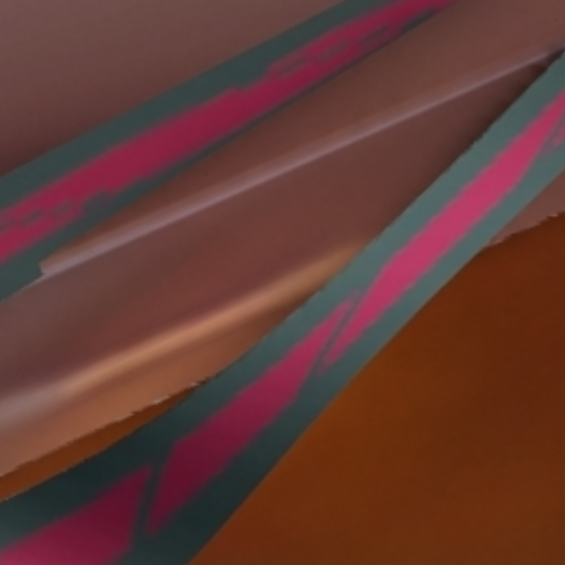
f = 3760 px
[request] What's the length of the vector from the surface at column 254, row 442 to the surface at column 481, row 211? Say it as you would aloud.
[reply] Sixty millimetres.
[request] I'd like the distance from the camera to the surface at column 481, row 211. Say it as you would aloud.
[reply] Six hundred twenty-two millimetres.
[request] For this image, determine the depth of the surface at column 37, row 120. Say it as you would aloud.
[reply] Six hundred fifty-three millimetres.
[request] please estimate depth for the surface at column 306, row 403
Say it as you would aloud.
[reply] Six hundred millimetres.
[request] Relative to the camera, is the surface at column 388, row 537 nearer than the surface at column 254, row 442? Return a boolean.
[reply] False
